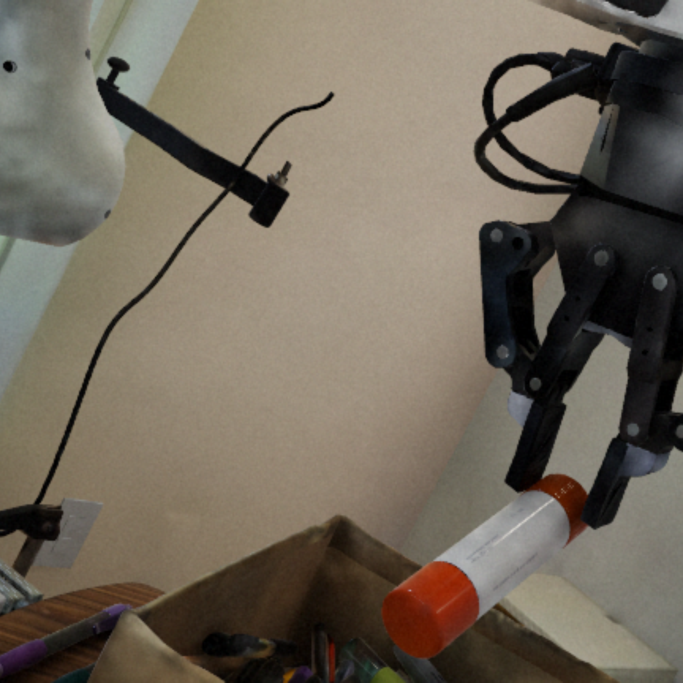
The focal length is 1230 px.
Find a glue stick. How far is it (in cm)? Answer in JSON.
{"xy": [501, 571], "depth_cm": 45.1}
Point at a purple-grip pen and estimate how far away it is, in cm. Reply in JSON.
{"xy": [3, 669], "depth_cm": 54.3}
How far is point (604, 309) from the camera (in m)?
0.475
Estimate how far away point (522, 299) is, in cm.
50.4
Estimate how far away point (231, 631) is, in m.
0.547
